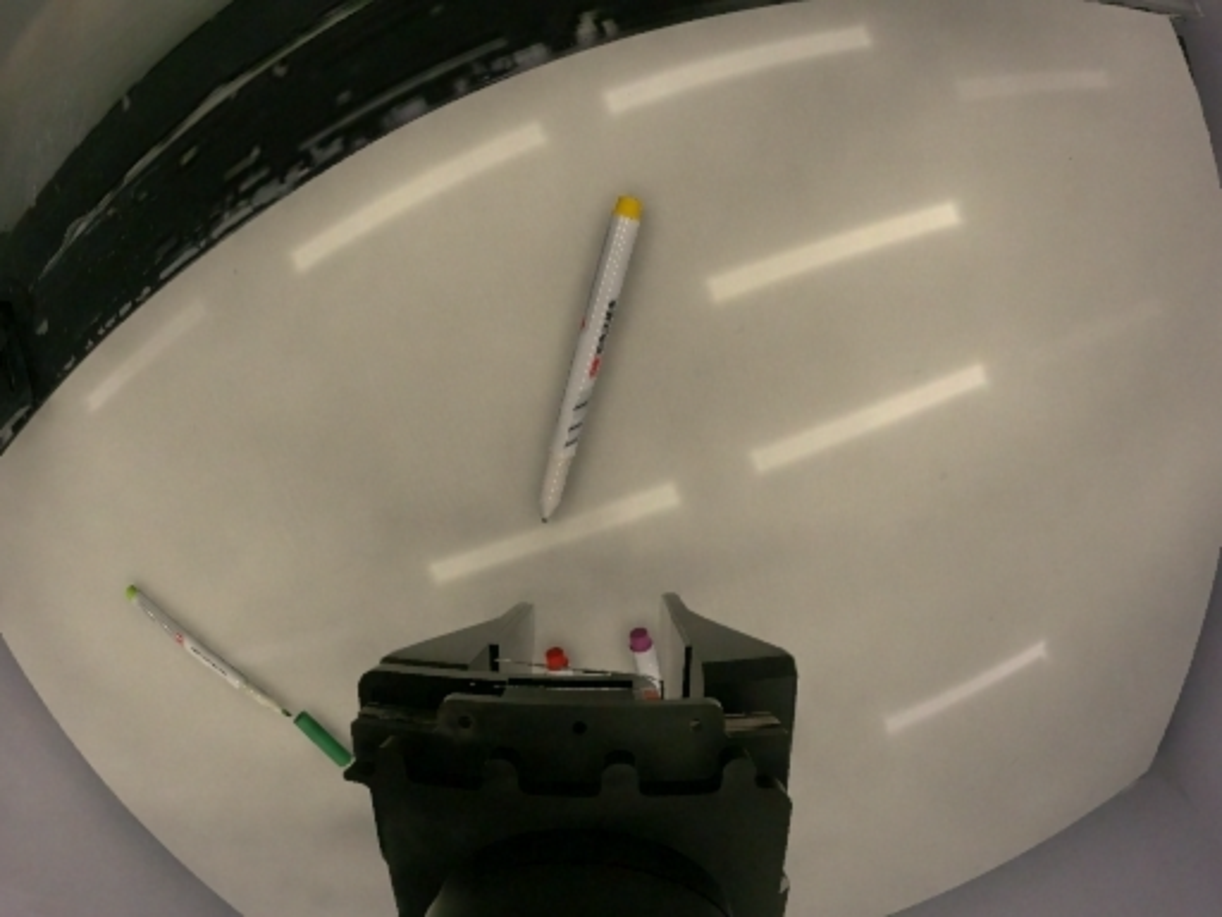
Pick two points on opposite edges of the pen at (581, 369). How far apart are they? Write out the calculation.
True size ≈ 12.7 cm
Opposite edges: (541, 515), (630, 198)
Apparent size = √((630 − 541)² + (515 − 198)²) = 329 px
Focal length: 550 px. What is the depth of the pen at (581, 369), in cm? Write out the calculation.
Distance from the camera = focal length × true size ÷ apparent size = 550 × 12.7 ÷ 329 = 21.2 cm
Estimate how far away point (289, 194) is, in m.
0.186
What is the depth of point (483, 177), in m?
0.186
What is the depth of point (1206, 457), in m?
0.212
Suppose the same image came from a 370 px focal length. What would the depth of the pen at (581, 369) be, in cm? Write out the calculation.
Distance from the camera = focal length × true size ÷ apparent size = 370 × 12.7 ÷ 329 = 14.3 cm
